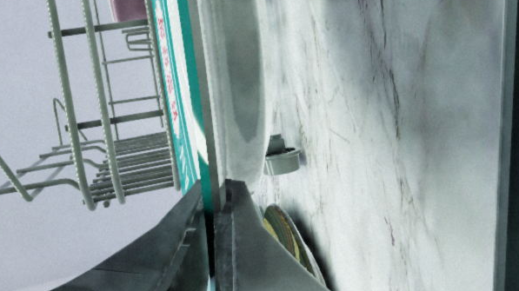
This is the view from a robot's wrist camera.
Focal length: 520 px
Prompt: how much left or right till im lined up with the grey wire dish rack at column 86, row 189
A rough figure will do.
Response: Left by 10 cm

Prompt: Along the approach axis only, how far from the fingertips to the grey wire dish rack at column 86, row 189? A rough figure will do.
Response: About 10 cm

